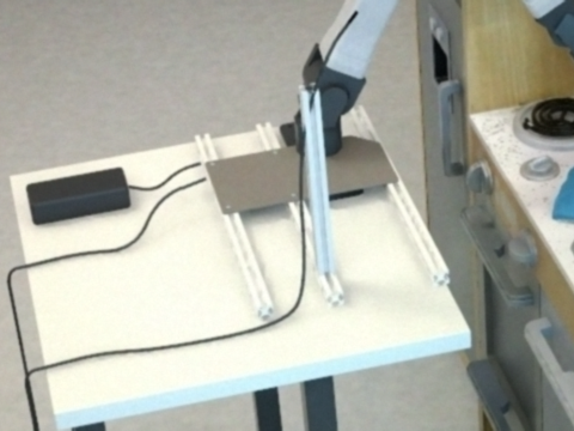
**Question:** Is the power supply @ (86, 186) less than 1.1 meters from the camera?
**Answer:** Nope.

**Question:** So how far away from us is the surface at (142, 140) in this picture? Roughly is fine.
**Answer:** 4.0 meters.

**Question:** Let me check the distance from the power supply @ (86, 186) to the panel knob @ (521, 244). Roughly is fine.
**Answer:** 0.6 meters.

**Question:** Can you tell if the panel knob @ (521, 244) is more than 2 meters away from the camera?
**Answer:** Yep.

